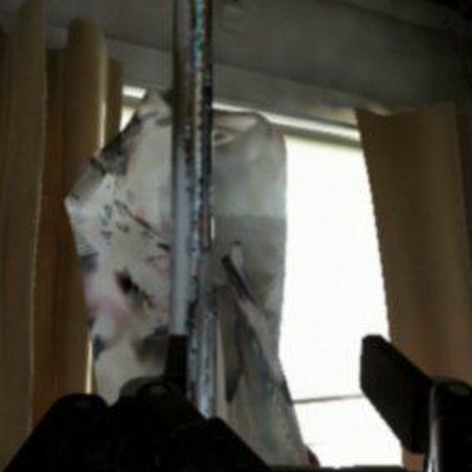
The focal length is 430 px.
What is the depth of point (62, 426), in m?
0.098
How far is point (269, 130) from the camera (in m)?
0.302
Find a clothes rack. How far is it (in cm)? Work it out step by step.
Location: (197, 224)
Edges: (170, 177), (213, 177)
Span in pixels = 213 - 170 = 43 px
Physical span: about 2.5 cm
Distance = focal length * physical span / span in pixels = 430 * 2.5 / 43 = 25.0 cm
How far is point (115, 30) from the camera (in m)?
1.370
